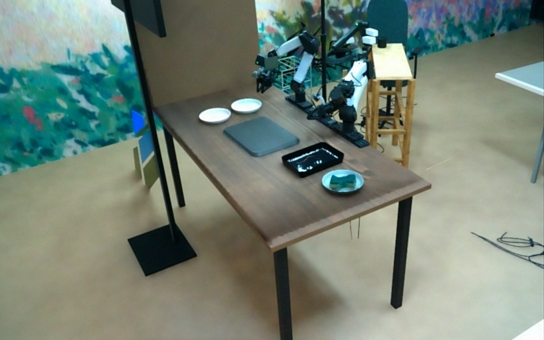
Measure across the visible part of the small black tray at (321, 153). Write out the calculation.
Physical span ≈ 27.8 cm
Edges: (287, 168), (339, 150)
Span in the image = sqrt((339 - 287)^2 + (168 - 150)^2) = 55 px
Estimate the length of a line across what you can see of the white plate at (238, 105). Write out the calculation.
Physical span ≈ 18.3 cm
Edges: (231, 105), (260, 105)
Span in the image = 260 - 231 = 29 px
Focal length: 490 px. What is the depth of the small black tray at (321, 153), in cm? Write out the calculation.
Depth = focal length * physical span / span in the image = 490 * 27.8 / 55 = 247.7 cm
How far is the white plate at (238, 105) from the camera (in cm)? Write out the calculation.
Depth = focal length * physical span / span in the image = 490 * 18.3 / 29 = 309.2 cm
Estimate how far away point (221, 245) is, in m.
3.143
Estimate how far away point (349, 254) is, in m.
2.988
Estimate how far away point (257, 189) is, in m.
2.265
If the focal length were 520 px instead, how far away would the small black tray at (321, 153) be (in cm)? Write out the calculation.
Depth = focal length * physical span / span in the image = 520 * 27.8 / 55 = 262.8 cm
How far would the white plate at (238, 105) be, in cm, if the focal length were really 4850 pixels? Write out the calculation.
Depth = focal length * physical span / span in the image = 4850 * 18.3 / 29 = 3060.5 cm
